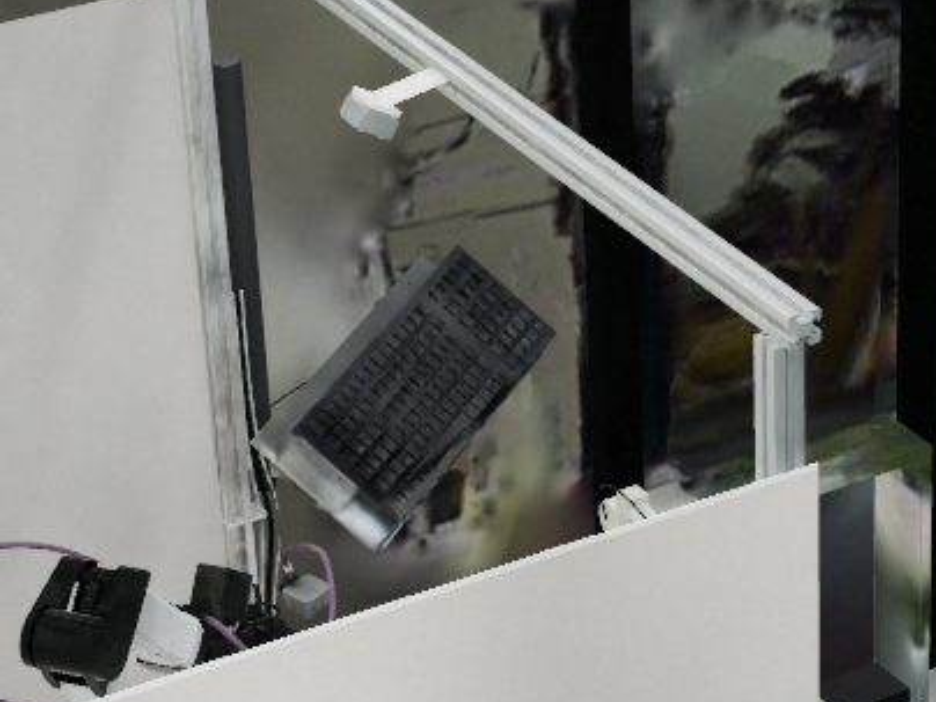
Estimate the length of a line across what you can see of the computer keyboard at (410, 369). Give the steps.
Actual size ~ 15.7 cm
Endpoints: (373, 337), (477, 429)
Size in the image = sqrt((477 - 373)**2 + (429 - 337)**2) = 139 px
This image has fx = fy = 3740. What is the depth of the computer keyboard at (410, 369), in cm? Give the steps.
Distance = focal length * actual size / size in the image = 3740 * 15.7 / 139 = 422.4 cm
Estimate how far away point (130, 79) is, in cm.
394.8
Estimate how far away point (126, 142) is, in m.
3.98
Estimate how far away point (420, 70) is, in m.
3.42
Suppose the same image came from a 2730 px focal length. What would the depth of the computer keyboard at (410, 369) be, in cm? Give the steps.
Distance = focal length * actual size / size in the image = 2730 * 15.7 / 139 = 308.4 cm
